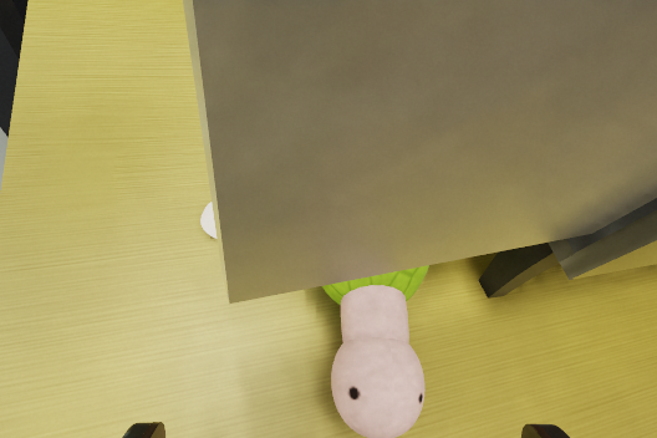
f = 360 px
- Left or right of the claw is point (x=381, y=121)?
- right
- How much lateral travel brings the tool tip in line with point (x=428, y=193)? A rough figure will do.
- 0.04 m right
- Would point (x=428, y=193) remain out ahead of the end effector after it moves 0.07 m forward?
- no
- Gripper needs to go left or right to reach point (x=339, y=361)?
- right
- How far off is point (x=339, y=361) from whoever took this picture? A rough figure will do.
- 0.24 m
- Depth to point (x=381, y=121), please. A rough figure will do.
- 0.09 m
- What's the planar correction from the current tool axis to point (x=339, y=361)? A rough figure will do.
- 0.01 m right, 0.06 m down
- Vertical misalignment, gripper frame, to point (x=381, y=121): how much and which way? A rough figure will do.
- 0.08 m up
